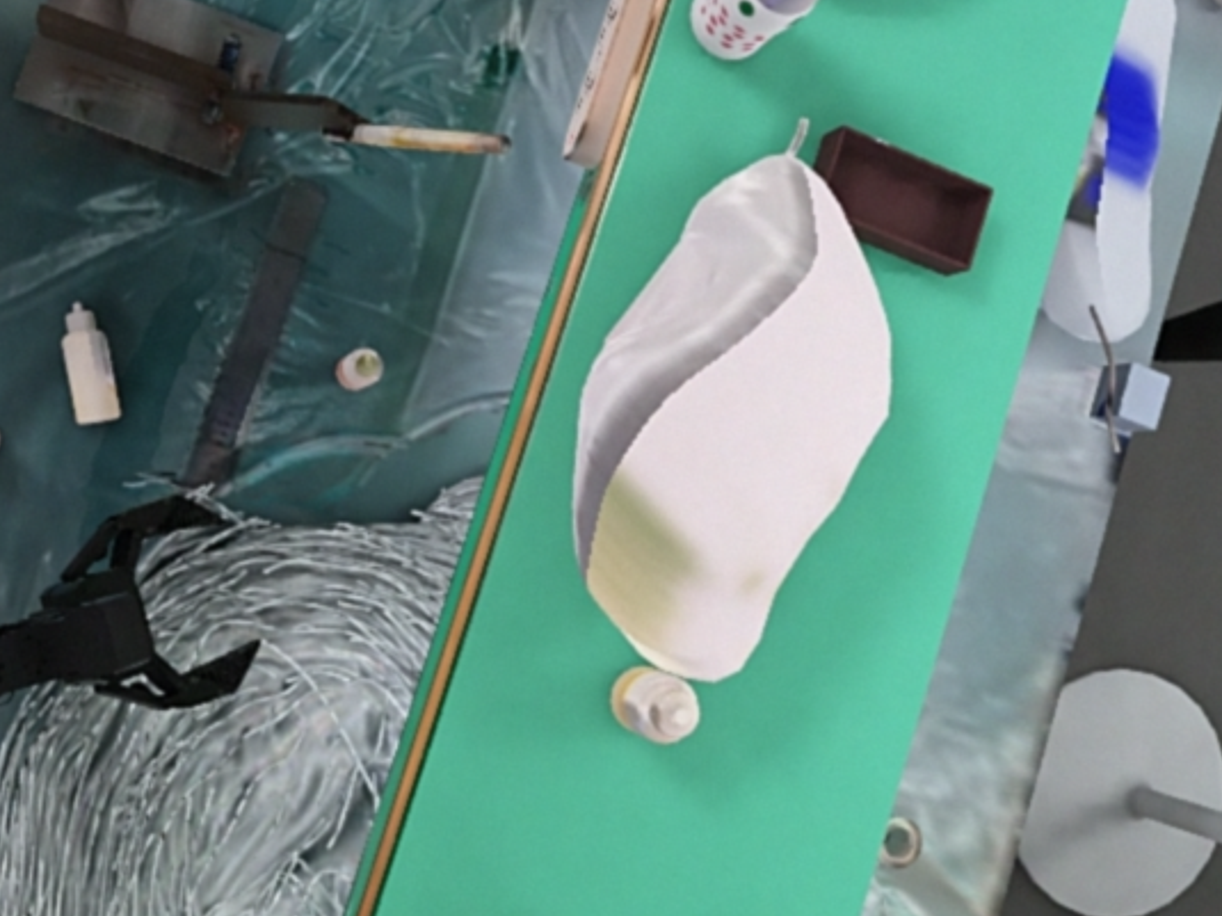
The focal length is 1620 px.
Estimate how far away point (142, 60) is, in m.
1.44
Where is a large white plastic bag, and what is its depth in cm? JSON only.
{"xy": [729, 492], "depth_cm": 94.0}
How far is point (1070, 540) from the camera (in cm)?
176.5
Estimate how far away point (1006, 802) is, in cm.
173.7
